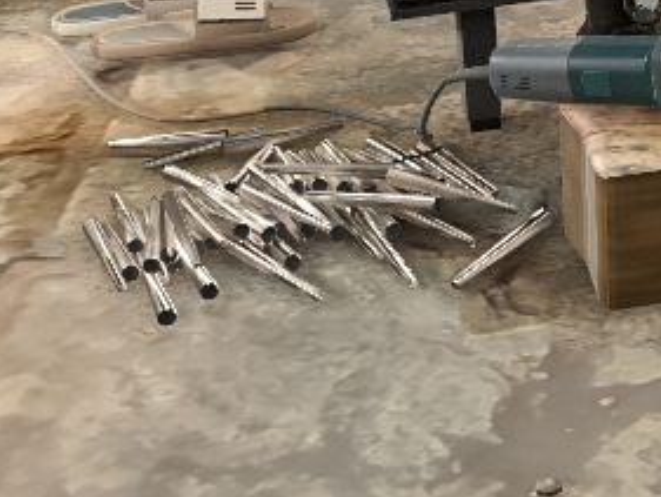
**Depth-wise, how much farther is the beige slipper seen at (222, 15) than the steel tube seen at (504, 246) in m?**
The range offset of the beige slipper seen at (222, 15) beyond the steel tube seen at (504, 246) is 0.6 m.

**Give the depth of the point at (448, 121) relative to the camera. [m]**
The image puts the point at (448, 121) at a depth of 2.0 m.

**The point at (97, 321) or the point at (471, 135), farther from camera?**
Of the point at (97, 321) and the point at (471, 135), the one with the larger depth is the point at (471, 135).

